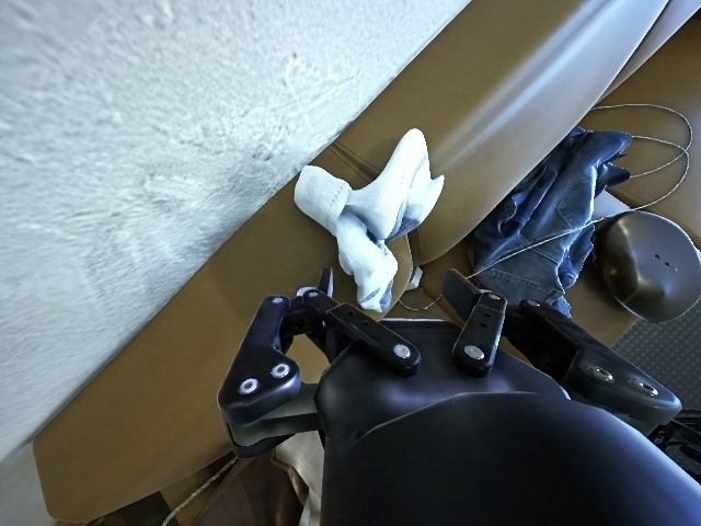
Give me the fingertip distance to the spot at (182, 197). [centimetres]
18.8 centimetres.
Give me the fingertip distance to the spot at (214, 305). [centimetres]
21.3 centimetres.
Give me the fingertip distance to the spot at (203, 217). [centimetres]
19.2 centimetres.
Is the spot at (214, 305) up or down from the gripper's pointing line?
Down.
